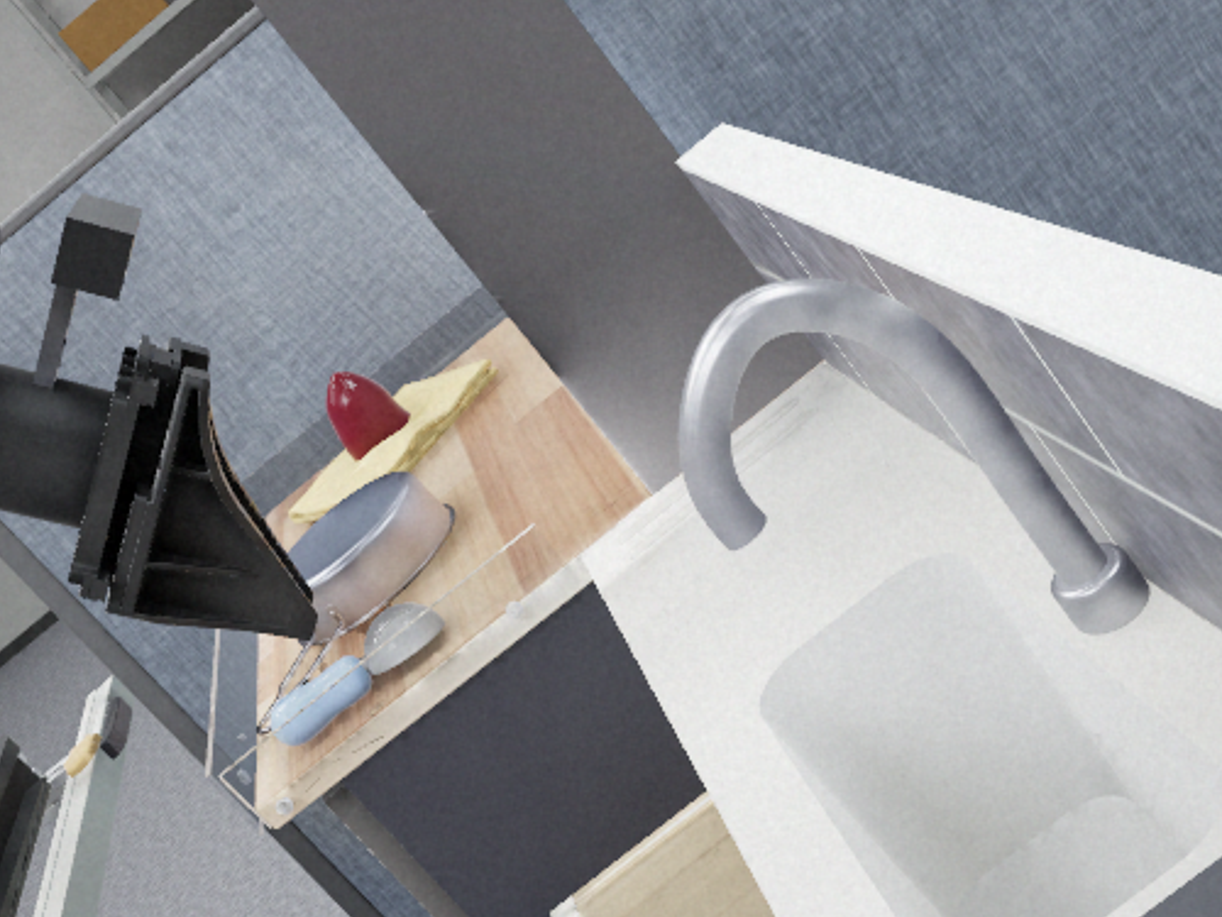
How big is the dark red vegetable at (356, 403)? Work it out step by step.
True size ≈ 4.6 cm
Edges: (334, 373), (383, 439)
Size in the image = √((383 - 334)² + (439 - 373)²) = 82 px
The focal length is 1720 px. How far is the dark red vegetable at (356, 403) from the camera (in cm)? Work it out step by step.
Depth = focal length · true size / size in the image = 1720 · 4.6 / 82 = 96.5 cm
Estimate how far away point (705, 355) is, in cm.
38.5
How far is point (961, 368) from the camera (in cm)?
39.1
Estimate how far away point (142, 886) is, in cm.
249.5
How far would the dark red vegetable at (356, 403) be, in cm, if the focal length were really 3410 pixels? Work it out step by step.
Depth = focal length · true size / size in the image = 3410 · 4.6 / 82 = 191.3 cm
